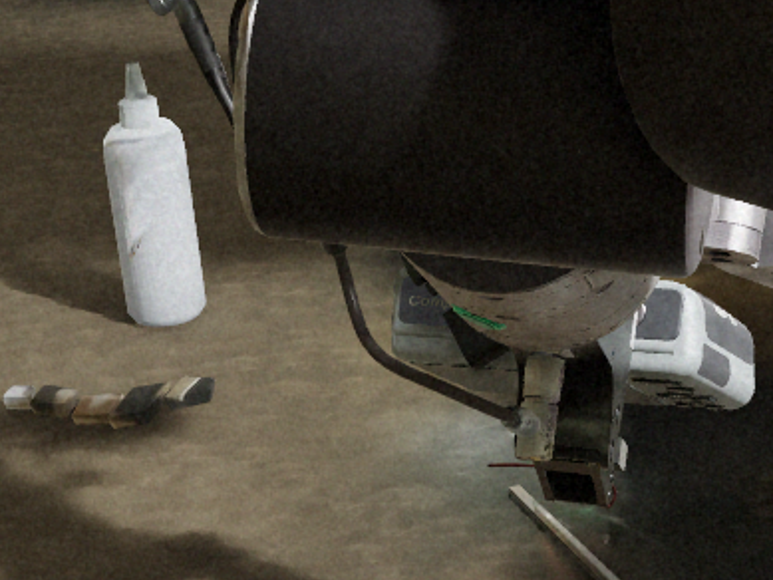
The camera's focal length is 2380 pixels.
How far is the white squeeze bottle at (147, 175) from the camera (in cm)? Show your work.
Actual size ≈ 12.9 cm
Endpoints: (131, 61), (169, 325)
Apparent size = sqrt((169 - 131)^2 + (325 - 61)^2) = 267 px
Depth = focal length * actual size / apparent size = 2380 * 12.9 / 267 = 115.0 cm
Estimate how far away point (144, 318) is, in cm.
117.2
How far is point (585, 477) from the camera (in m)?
0.66
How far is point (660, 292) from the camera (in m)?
0.67
